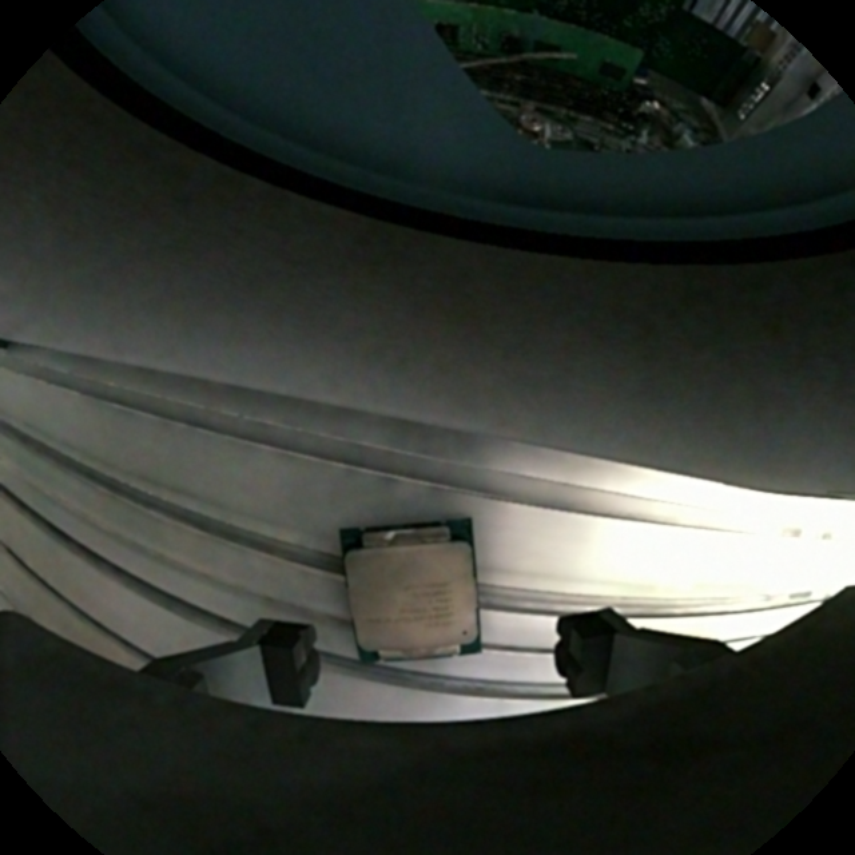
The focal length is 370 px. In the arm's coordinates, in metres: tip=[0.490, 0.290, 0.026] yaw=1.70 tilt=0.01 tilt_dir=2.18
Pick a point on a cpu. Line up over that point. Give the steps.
Cpu: at (402, 595)
Where the gripper would land: (434, 605)
Gap right in the image ≈ -0.011 m
Gap up in the image ≈ 0.003 m
Image right, in the arm's axes = (cos(yaw), sin(yaw)) = (cos(1.70), sin(1.70)) = (-0.129, 0.992)
Image up, in the arm's axes = (-sin(yaw), cos(yaw)) = (-0.992, -0.129)
Move = gap right · image right + gap up · image up = -0.011 · (-0.129, 0.992) + 0.003 · (-0.992, -0.129) = (-0.002, -0.011) m
Target = tip + move = (0.490, 0.290) + (-0.002, -0.011) = (0.488, 0.279) m
Distance to move = √((-0.002)² + (-0.011)²) = 0.011 m
Lined up before moving (within 0.02 m)? 0.011 < 0.02, so yes
